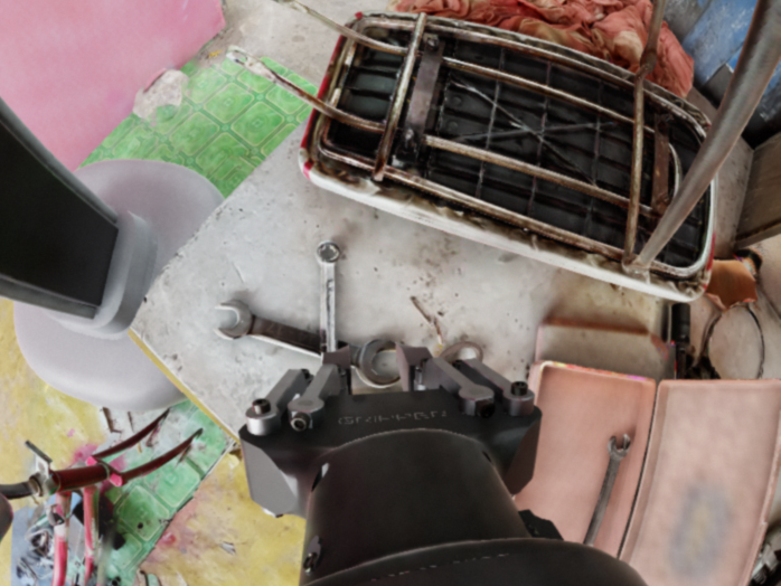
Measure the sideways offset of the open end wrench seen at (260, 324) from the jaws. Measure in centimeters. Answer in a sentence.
In the left-right direction, the open end wrench seen at (260, 324) is displaced from the claw by 7.5cm to the left.

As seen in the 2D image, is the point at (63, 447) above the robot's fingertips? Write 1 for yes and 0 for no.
0.

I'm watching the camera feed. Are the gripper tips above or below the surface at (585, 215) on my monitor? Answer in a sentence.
In the picture, the gripper tips are below the surface at (585, 215).

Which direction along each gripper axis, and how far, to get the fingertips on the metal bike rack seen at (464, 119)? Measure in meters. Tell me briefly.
You'd move 0.073m to the right, 0.147m up and 0.069m forward.

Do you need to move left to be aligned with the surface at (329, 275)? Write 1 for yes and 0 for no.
1

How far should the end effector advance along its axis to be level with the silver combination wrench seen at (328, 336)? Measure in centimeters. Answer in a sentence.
The silver combination wrench seen at (328, 336) lies ahead of the gripper tips, along the gripper axis, by 5.1cm.

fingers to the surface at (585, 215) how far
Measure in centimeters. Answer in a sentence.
The distance from the fingertips to the surface at (585, 215) is 18.5cm.

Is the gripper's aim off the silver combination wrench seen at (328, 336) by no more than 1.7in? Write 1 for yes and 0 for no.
1

